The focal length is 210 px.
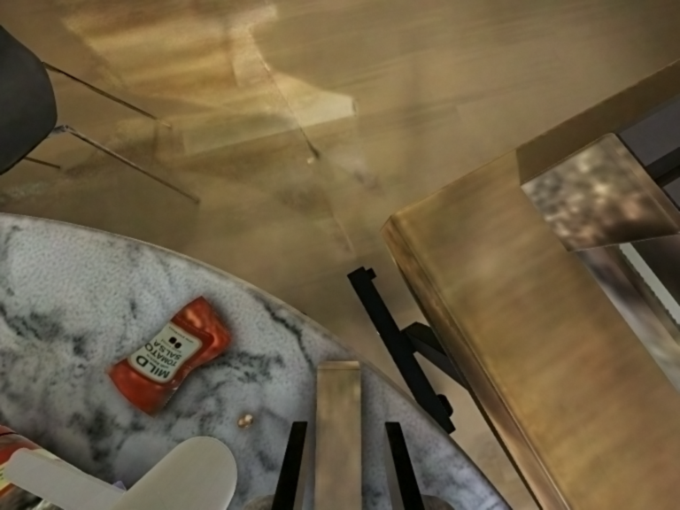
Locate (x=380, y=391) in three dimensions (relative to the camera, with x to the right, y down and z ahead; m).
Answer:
(0.026, 0.087, 0.136)

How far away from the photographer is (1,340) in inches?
5.45

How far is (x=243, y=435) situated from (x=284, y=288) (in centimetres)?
76.9

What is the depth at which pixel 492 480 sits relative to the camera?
77.7cm

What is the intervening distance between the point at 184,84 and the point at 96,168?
0.56 metres

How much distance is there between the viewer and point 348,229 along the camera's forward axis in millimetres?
924

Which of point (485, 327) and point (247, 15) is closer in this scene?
point (485, 327)

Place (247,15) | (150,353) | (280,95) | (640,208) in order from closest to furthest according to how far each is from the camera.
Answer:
(640,208) → (150,353) → (280,95) → (247,15)

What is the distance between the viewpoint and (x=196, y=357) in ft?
0.43

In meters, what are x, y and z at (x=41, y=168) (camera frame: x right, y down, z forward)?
(-1.337, -0.386, 0.955)

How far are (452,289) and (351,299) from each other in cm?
80.1

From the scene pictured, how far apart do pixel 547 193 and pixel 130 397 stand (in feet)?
0.80

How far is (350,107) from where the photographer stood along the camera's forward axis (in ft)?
3.35

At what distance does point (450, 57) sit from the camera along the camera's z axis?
1.07 metres

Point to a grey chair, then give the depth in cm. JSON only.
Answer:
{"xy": [36, 115], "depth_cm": 49.1}

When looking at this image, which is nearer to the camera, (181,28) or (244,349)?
(244,349)

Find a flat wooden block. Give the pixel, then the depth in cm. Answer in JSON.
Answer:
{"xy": [339, 411], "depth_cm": 12.0}

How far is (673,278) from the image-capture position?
0.239 feet

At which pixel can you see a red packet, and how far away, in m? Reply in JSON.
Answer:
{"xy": [160, 358], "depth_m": 0.128}

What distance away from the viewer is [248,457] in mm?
129
